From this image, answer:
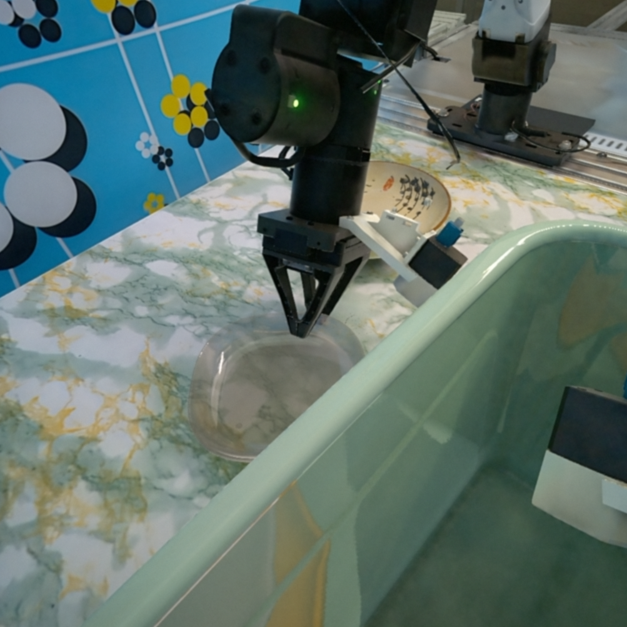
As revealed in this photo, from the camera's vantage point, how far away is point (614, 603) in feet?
0.854

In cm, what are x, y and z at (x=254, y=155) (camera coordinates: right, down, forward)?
(-4.1, -11.1, 31.8)

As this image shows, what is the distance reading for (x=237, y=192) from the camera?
1.994 ft

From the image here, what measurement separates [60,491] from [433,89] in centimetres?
78.9

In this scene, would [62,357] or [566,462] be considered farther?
[62,357]

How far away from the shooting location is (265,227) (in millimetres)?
336

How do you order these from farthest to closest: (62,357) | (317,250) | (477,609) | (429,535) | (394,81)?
(394,81), (62,357), (317,250), (429,535), (477,609)

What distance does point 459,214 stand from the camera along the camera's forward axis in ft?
1.749

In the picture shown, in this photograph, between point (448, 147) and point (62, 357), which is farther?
point (448, 147)

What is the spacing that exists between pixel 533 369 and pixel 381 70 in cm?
80.8

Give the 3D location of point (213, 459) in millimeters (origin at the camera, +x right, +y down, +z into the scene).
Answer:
(-76, 110, 345)

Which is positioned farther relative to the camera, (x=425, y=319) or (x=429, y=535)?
(x=429, y=535)

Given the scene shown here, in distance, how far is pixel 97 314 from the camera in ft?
1.527

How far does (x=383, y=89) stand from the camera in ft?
2.636

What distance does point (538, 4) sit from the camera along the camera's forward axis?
1.578ft

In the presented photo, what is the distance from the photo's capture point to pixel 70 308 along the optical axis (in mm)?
475

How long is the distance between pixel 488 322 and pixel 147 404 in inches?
11.60

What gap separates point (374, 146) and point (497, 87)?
0.174 m

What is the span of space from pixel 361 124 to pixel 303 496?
264 millimetres

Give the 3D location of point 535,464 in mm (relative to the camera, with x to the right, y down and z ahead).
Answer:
(144, 98, 295)

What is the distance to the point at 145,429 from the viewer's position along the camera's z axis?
0.368 meters

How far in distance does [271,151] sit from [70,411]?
1.511ft

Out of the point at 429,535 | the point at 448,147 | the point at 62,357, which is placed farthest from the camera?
the point at 448,147
